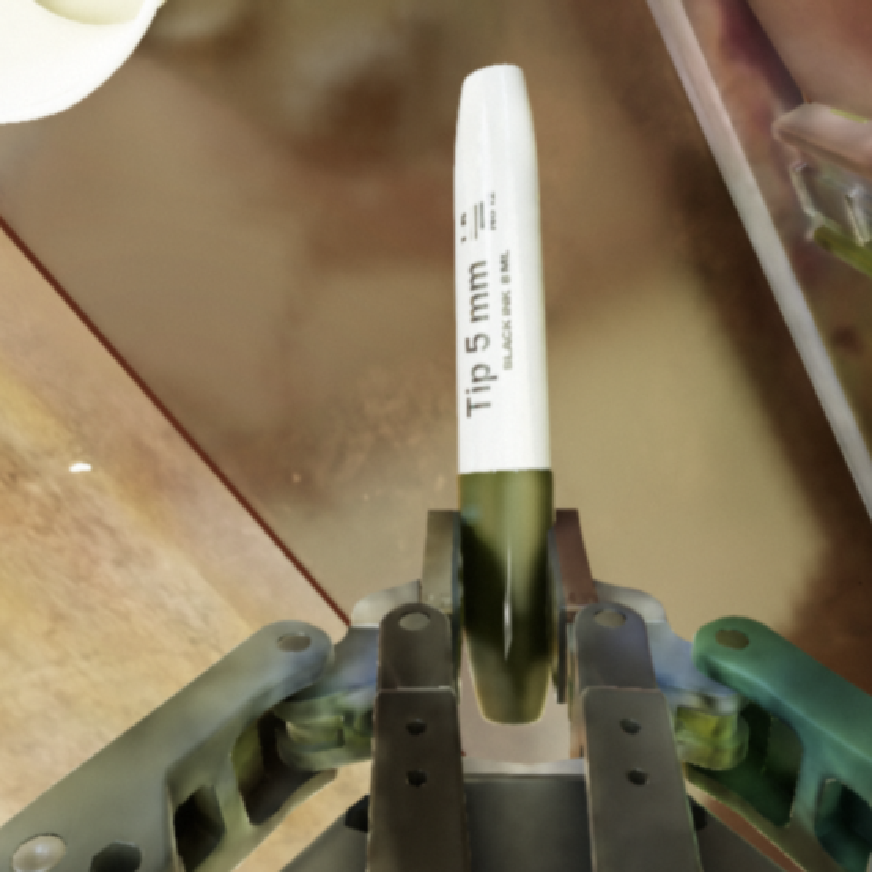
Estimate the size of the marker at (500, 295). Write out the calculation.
Physical size ≈ 8.5 cm
Opposite edges: (497, 64), (504, 470)
Size in the image = √((504 - 497)² + (470 - 64)²) = 406 px
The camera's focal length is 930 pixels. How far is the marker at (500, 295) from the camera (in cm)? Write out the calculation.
Depth = focal length × physical size / size in the image = 930 × 8.5 / 406 = 19.5 cm
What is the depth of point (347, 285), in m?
0.334
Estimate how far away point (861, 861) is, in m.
0.132
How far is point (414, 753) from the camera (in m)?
0.119
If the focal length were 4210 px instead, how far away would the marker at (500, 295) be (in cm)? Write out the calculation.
Depth = focal length × physical size / size in the image = 4210 × 8.5 / 406 = 88.1 cm
